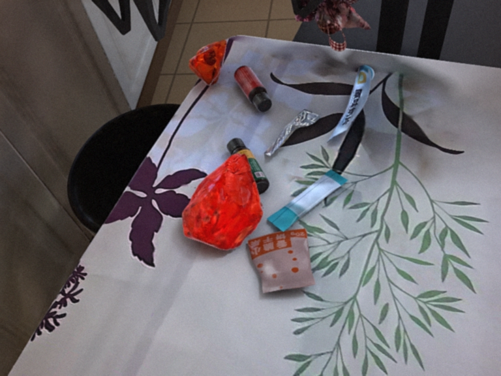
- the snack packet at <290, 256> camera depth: 43 cm.
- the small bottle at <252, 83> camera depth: 57 cm.
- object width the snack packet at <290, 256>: 5 cm.
